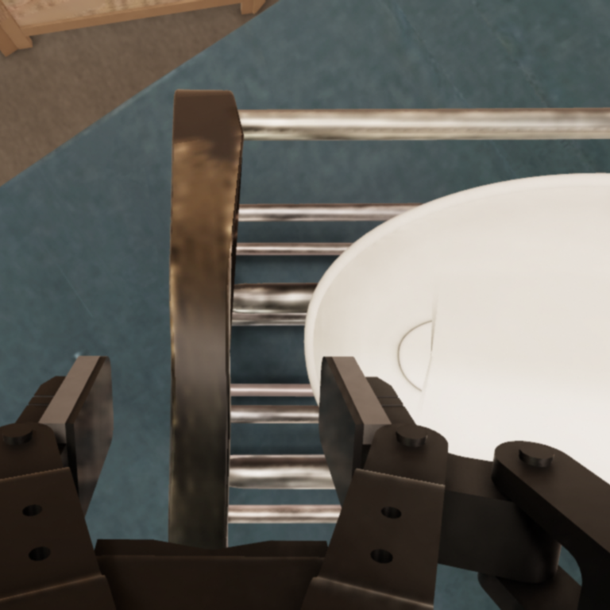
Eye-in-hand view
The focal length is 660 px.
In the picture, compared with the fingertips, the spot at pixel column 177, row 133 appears higher.
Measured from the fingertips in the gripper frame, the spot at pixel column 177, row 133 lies 1 cm to the left, 6 cm up and 5 cm forward.
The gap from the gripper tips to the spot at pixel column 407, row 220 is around 8 cm.
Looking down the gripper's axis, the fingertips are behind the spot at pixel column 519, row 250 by 3 cm.
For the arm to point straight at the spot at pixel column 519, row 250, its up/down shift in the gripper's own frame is 3 cm up.
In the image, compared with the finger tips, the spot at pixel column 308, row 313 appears higher.
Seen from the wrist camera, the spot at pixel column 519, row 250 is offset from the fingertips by 8 cm to the right.
